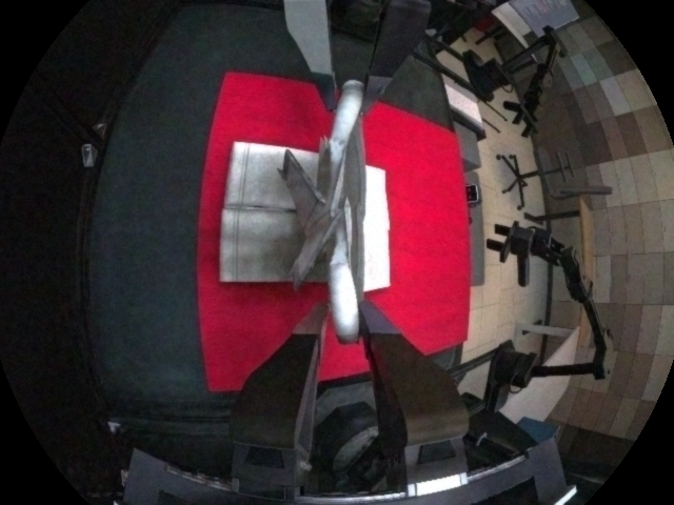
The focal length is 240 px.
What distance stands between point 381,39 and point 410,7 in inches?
0.92

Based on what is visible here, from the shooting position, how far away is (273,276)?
10.23 inches

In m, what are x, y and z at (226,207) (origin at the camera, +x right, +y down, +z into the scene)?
(-0.121, -0.049, 0.246)

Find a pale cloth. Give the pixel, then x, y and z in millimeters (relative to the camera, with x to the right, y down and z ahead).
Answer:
[347, 229], at (6, -13, 138)

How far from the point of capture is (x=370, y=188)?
11.74 inches

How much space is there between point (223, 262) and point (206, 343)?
9.5cm

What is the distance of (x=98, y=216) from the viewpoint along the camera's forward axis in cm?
23.8

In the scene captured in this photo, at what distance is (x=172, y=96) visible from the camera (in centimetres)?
28.4

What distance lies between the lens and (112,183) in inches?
9.75

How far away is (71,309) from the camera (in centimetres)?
19.5

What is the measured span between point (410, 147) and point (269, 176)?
0.236 meters

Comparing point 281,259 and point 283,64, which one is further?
point 283,64

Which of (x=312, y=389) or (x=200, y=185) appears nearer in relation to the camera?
(x=312, y=389)

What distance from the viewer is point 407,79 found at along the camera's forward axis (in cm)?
48.9

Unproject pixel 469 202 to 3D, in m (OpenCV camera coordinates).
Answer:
(0.307, -0.116, 0.502)

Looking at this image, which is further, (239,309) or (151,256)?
(151,256)

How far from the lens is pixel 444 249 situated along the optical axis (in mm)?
379

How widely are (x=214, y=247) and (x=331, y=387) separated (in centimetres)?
27.1
